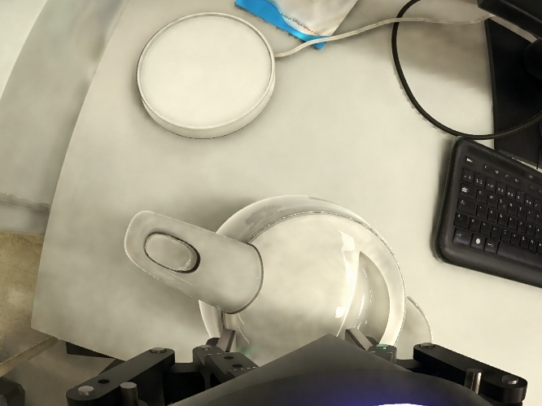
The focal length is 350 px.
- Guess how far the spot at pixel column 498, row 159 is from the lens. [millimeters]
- 400 mm.
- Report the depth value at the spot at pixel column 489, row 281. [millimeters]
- 405 mm.
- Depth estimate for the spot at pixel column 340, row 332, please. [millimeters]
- 184 mm.
